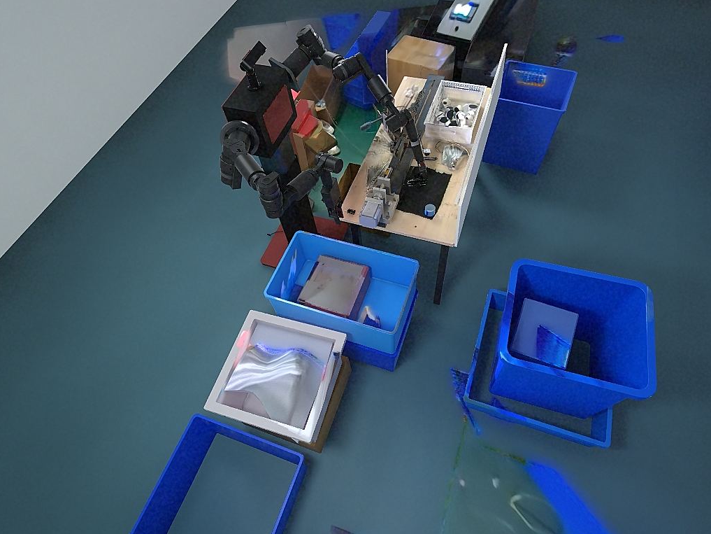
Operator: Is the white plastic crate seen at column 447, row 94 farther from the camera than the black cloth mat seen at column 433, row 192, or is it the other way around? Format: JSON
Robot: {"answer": "white plastic crate"}
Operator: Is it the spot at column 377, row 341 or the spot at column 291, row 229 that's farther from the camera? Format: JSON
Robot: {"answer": "spot at column 291, row 229"}
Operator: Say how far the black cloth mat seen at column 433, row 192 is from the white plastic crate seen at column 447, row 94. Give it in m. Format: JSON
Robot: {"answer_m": 0.75}
